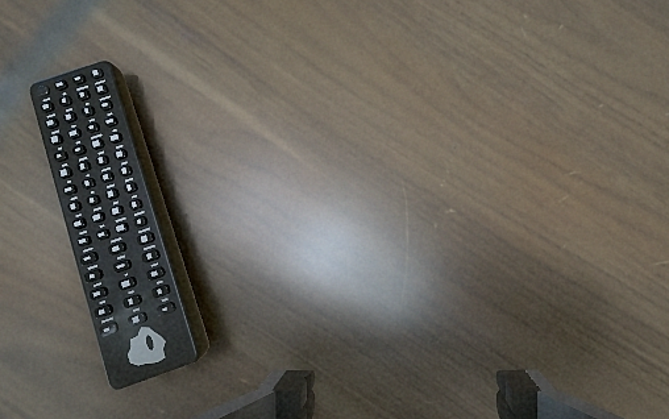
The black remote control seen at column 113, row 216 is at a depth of 19.2cm.
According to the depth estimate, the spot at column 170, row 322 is 18.1cm from the camera.
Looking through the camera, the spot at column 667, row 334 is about 14.7cm away.
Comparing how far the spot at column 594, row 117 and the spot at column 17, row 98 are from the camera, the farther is the spot at column 17, row 98.
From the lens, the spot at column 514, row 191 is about 17.1cm away.
